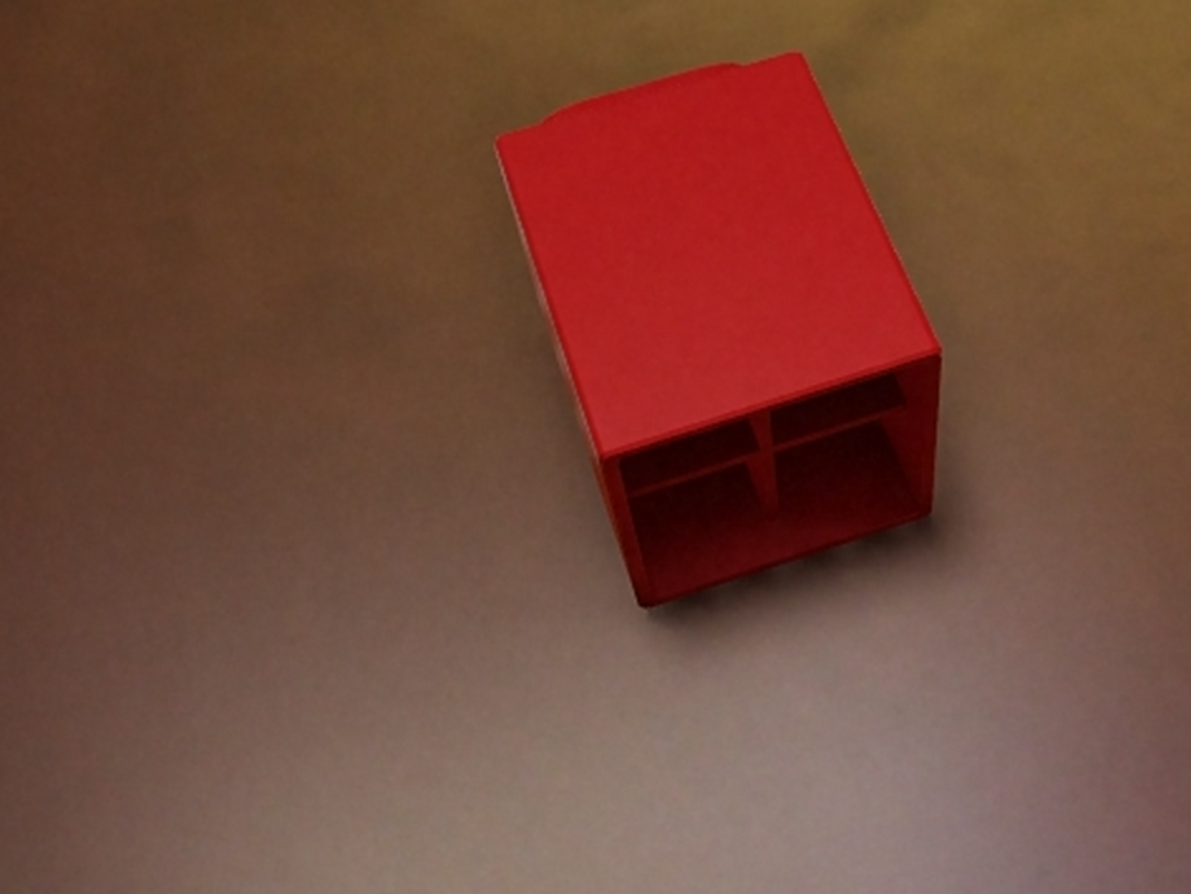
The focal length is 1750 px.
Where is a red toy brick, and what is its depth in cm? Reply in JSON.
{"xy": [786, 351], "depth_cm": 15.4}
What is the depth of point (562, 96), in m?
0.212
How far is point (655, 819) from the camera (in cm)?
16.5
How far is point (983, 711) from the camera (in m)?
0.169
